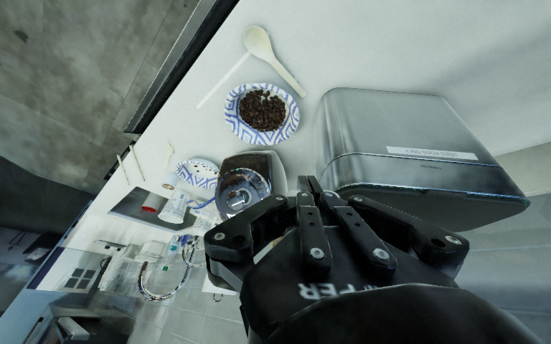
Could you work out the distance between the spoon at <252, 43> and the paper cup at <169, 214> (meters)? Return JSON.
Answer: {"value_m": 0.614}
How far back from the lens is the paper cup at <169, 214> (meters)? Return JSON.
Answer: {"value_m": 0.645}
How far away from the viewer does the bowl at <192, 175> sit (meters)? Return JSON.
Answer: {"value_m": 0.602}
Camera-to-spot at <302, 229> range (meters)? Return JSON.
Answer: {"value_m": 0.084}
How far does the spot at <133, 182> lie from the point of view of this shot (meters)? Return JSON.
Answer: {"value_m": 0.710}
How far is the spoon at <252, 43> from me, looking through this camera (meters)? Return JSON.
Answer: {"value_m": 0.285}
